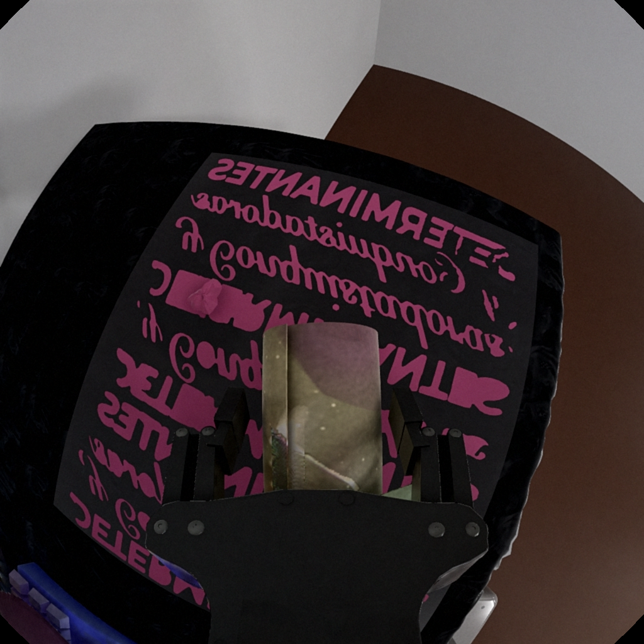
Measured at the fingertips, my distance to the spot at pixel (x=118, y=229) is twenty centimetres.
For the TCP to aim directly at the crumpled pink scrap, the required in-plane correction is six centimetres left and three centimetres up.
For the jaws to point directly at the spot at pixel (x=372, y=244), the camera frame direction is up.
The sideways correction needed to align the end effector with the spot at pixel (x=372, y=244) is three centimetres right.
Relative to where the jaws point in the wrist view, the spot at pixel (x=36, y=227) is nine centimetres up.
